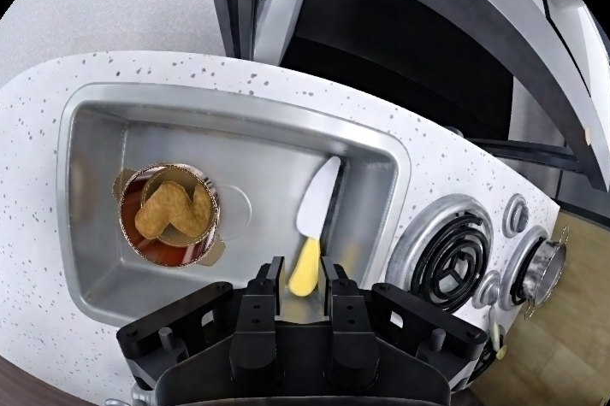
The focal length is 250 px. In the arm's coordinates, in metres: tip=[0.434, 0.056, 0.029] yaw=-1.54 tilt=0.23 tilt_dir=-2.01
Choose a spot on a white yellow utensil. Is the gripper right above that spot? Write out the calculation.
White yellow utensil: pixel (318, 199)
Where the gripper would land: (282, 229)
Offset right in the image ~ 0.031 m
Offset up in the image ~ 0.030 m
Image right, in the arm's axes = (cos(yaw), sin(yaw)) = (cos(-1.54), sin(-1.54)) = (0.031, -1.000)
Image up, in the arm's axes = (-sin(yaw), cos(yaw)) = (1.000, 0.031)
Move = offset right * image right + offset up * image up = 0.031 * (0.031, -1.000) + 0.030 * (1.000, 0.031) = (0.031, -0.030) m
Goal = tip + move = (0.434, 0.056) + (0.031, -0.030) = (0.465, 0.026) m
Length of the move = sqrt(0.031**2 + (-0.030)**2) = 0.043 m
Lined up (within 0.02 m)? 0.043 >= 0.02, so no
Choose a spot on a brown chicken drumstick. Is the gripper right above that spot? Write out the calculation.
Brown chicken drumstick: pixel (168, 199)
Where the gripper would land: (282, 229)
Offset right in the image ~ -0.096 m
Offset up in the image ~ 0.039 m
Image right, in the arm's axes = (cos(yaw), sin(yaw)) = (cos(-1.54), sin(-1.54)) = (0.031, -1.000)
Image up, in the arm's axes = (-sin(yaw), cos(yaw)) = (1.000, 0.031)
Move = offset right * image right + offset up * image up = -0.096 * (0.031, -1.000) + 0.039 * (1.000, 0.031) = (0.036, 0.097) m
Goal = tip + move = (0.434, 0.056) + (0.036, 0.097) = (0.470, 0.153) m
Length of the move = sqrt(0.036**2 + 0.097**2) = 0.103 m
Lined up (within 0.02 m)? 0.103 >= 0.02, so no
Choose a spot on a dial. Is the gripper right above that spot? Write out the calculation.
Dial: pixel (523, 218)
Where the gripper would land: (282, 229)
Offset right in the image ~ 0.252 m
Offset up in the image ~ 0.024 m
Image right, in the arm's axes = (cos(yaw), sin(yaw)) = (cos(-1.54), sin(-1.54)) = (0.031, -1.000)
Image up, in the arm's axes = (-sin(yaw), cos(yaw)) = (1.000, 0.031)
Move = offset right * image right + offset up * image up = 0.252 * (0.031, -1.000) + 0.024 * (1.000, 0.031) = (0.032, -0.251) m
Goal = tip + move = (0.434, 0.056) + (0.032, -0.251) = (0.466, -0.195) m
Length of the move = sqrt(0.032**2 + (-0.251)**2) = 0.253 m
Lined up (within 0.02 m)? 0.253 >= 0.02, so no
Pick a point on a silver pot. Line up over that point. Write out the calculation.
Silver pot: pixel (532, 288)
Where the gripper would land: (282, 229)
Offset right in the image ~ 0.298 m
Offset up in the image ~ -0.063 m
Image right, in the arm's axes = (cos(yaw), sin(yaw)) = (cos(-1.54), sin(-1.54)) = (0.031, -1.000)
Image up, in the arm's axes = (-sin(yaw), cos(yaw)) = (1.000, 0.031)
Move = offset right * image right + offset up * image up = 0.298 * (0.031, -1.000) + (-0.063) * (1.000, 0.031) = (-0.054, -0.300) m
Goal = tip + move = (0.434, 0.056) + (-0.054, -0.300) = (0.380, -0.244) m
Length of the move = sqrt((-0.054)**2 + (-0.300)**2) = 0.305 m
Lined up before moving (within 0.02 m)? 0.305 >= 0.02, so no
